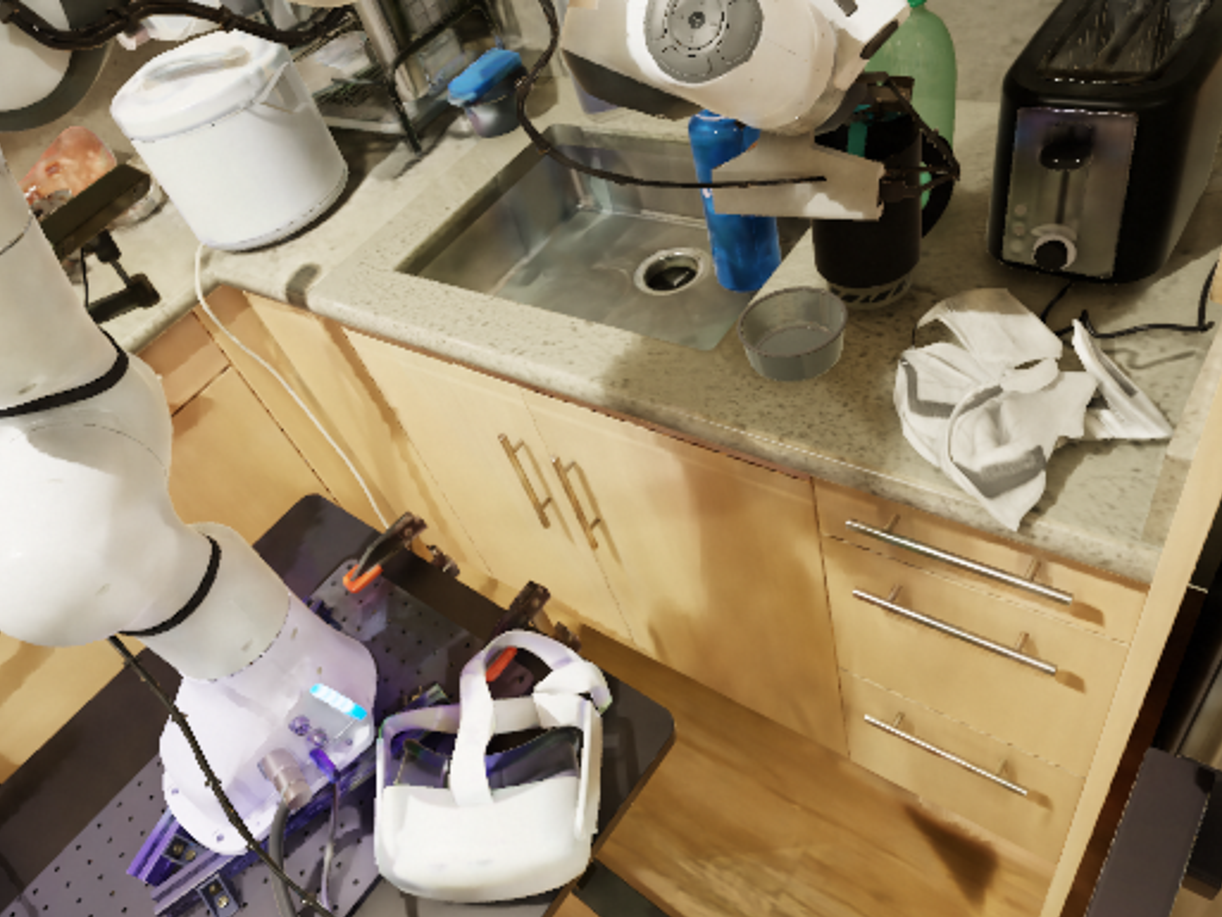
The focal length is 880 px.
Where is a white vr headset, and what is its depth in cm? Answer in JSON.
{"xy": [532, 818], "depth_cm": 68.8}
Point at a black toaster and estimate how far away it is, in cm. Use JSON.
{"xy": [1139, 75], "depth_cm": 73.2}
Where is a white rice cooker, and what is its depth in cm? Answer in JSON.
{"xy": [239, 156], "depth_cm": 126.8}
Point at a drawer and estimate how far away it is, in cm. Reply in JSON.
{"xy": [894, 722], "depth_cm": 114.0}
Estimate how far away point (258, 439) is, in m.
1.573
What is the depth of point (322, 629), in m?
0.816
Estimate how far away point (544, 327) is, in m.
1.053
